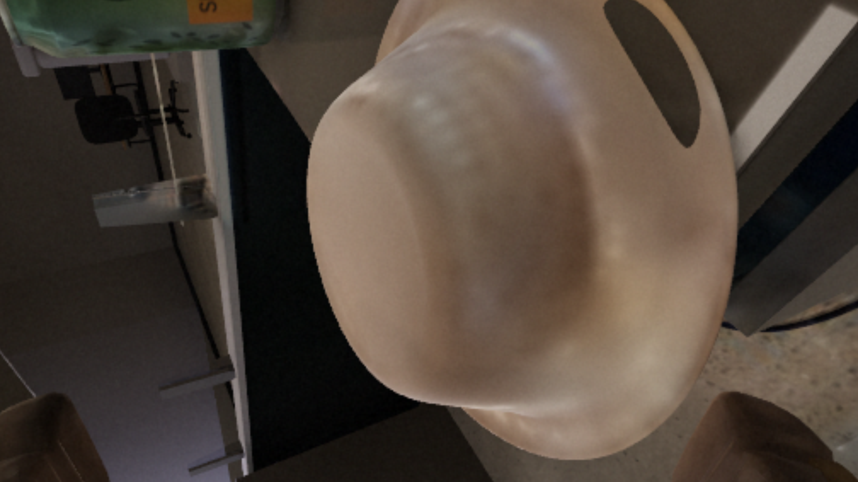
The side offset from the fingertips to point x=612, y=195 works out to 2 in to the right.
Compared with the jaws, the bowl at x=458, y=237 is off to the right.
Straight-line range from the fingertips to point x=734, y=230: 3 in.
